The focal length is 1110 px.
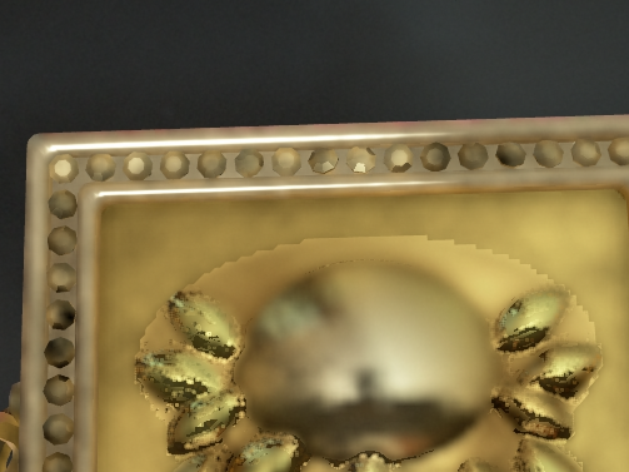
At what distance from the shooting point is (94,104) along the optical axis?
15.0 centimetres

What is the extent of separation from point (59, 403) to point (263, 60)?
0.096 m

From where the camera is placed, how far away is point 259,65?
150 millimetres

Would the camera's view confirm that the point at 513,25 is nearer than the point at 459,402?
No

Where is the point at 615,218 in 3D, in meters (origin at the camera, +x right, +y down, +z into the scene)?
(0.017, -0.001, 0.062)

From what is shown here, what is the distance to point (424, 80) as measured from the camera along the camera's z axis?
149 mm

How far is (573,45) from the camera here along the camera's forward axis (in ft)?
0.490

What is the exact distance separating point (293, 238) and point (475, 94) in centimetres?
9.1

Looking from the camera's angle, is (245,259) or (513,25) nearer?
(245,259)

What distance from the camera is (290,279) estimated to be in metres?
0.062

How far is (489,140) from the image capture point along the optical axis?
0.206 feet

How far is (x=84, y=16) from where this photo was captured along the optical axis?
0.152 m

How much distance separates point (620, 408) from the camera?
6.0 centimetres

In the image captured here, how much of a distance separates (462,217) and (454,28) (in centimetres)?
9.2

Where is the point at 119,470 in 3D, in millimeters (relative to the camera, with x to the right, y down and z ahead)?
(-11, 13, 60)

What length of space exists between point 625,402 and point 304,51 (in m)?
0.098

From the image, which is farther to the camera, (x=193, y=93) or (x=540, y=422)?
(x=193, y=93)

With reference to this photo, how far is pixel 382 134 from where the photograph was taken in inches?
2.46

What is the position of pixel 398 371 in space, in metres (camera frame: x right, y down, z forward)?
(0.004, 0.007, 0.059)

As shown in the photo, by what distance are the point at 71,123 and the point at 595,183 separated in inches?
3.95

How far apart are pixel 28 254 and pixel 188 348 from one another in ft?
0.034
